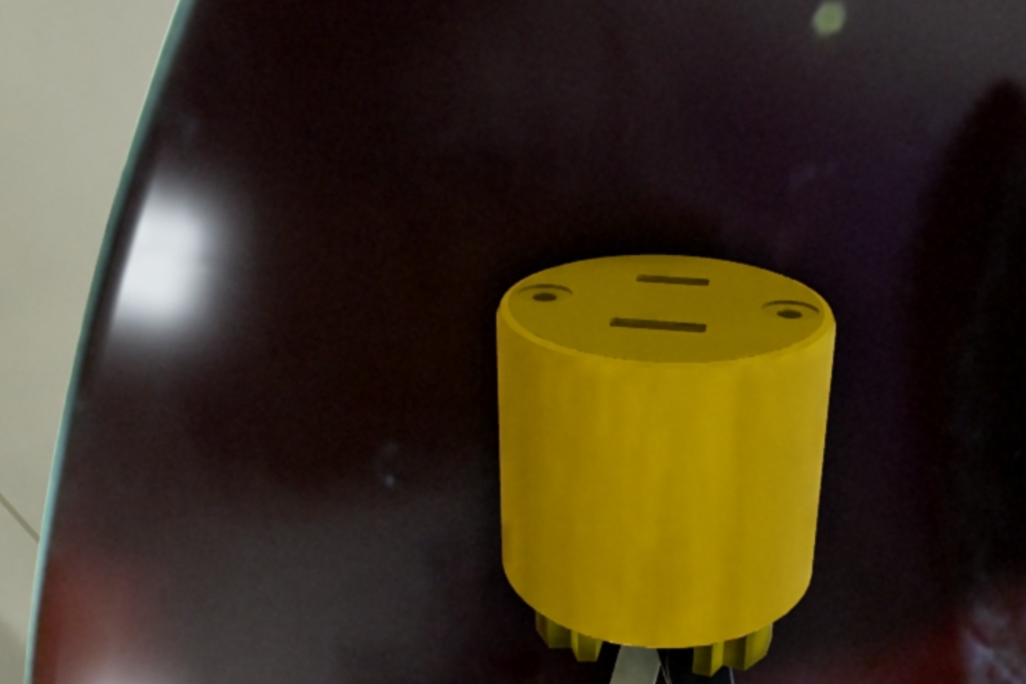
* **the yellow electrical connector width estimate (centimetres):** 2.9
